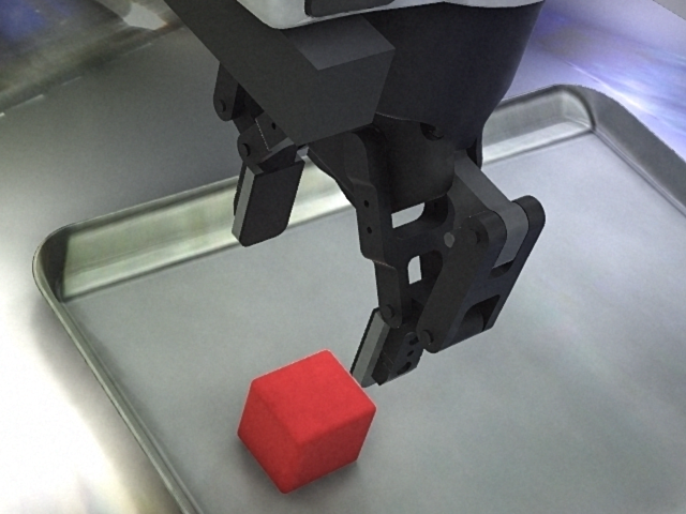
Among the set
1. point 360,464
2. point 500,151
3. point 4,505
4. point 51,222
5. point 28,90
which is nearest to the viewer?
point 4,505

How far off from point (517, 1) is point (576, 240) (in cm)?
35.3

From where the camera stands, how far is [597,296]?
2.267 ft

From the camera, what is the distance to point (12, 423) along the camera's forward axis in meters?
0.562

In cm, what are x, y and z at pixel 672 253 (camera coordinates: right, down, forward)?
(17.2, -0.2, 72.8)

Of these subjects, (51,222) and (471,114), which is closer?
(471,114)

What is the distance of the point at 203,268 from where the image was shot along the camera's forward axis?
0.643 m

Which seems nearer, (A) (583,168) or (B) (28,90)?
(B) (28,90)

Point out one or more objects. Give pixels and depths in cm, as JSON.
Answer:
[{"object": "red block", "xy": [316, 418], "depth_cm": 54.7}]

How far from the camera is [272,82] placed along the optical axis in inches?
14.06

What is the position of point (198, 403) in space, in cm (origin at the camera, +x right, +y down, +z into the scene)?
(-6.1, 6.2, 58.7)

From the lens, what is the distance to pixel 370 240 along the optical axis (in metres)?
0.449

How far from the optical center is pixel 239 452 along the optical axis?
1.882 feet

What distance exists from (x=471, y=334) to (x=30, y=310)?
0.234 m

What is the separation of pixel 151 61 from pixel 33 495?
28.5 cm

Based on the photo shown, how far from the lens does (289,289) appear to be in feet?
2.119

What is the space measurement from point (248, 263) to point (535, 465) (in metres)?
0.162

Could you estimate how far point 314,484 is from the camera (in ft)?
1.873
